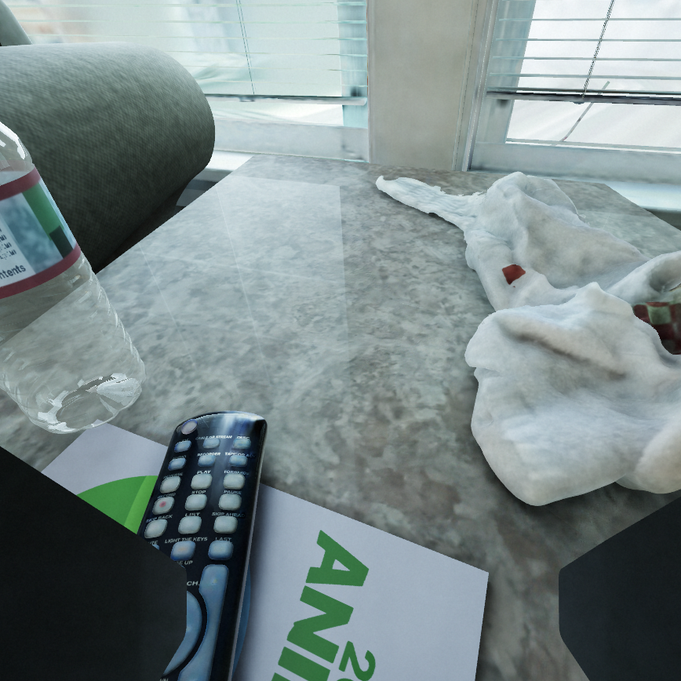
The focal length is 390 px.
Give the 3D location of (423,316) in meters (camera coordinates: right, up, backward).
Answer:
(0.065, 0.019, -0.298)

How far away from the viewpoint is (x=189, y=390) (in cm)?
25.8

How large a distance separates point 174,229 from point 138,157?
7.4 cm

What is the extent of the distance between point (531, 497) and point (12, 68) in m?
0.500

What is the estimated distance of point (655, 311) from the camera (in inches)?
8.60

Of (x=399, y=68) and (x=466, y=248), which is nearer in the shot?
(x=466, y=248)

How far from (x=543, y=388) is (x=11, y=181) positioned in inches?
10.53

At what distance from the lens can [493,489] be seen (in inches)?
7.80

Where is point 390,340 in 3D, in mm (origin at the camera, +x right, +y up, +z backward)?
(37, 0, -280)

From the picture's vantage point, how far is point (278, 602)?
0.544ft

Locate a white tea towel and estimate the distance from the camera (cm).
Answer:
[560, 341], 22.3 cm

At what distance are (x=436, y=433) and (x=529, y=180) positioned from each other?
0.246 metres

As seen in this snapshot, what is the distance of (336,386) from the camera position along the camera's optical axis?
0.253 metres

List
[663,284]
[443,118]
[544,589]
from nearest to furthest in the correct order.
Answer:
[544,589]
[663,284]
[443,118]

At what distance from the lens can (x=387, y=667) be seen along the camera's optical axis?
148mm

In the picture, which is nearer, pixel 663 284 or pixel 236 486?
pixel 236 486

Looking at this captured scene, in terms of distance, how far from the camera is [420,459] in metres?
0.213

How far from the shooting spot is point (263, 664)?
0.498ft
